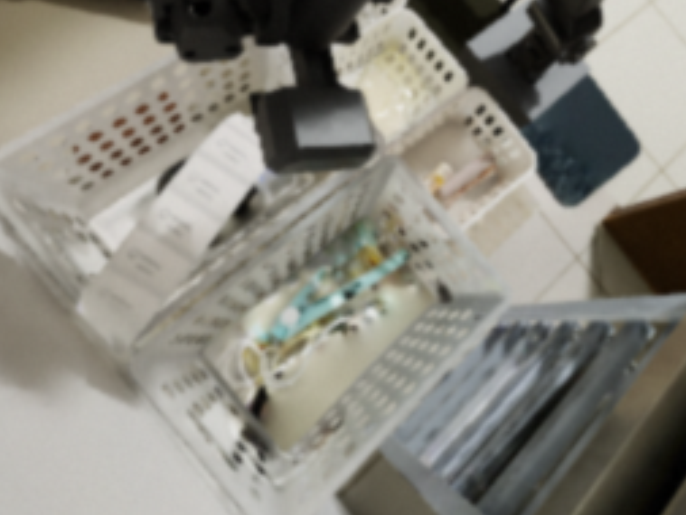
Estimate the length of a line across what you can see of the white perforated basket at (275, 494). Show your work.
Real size ≈ 29.6 cm
Opposite edges: (198, 457), (466, 234)
Size in the image = √((466 - 198)² + (457 - 234)²) = 349 px
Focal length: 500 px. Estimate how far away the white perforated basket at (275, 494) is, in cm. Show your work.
Distance = focal length × real size / size in the image = 500 × 29.6 / 349 = 42.4 cm
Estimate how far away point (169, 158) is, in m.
0.549
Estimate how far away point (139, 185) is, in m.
0.534
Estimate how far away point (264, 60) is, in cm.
55.4
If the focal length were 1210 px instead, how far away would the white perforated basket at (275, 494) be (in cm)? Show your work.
Distance = focal length × real size / size in the image = 1210 × 29.6 / 349 = 102.6 cm
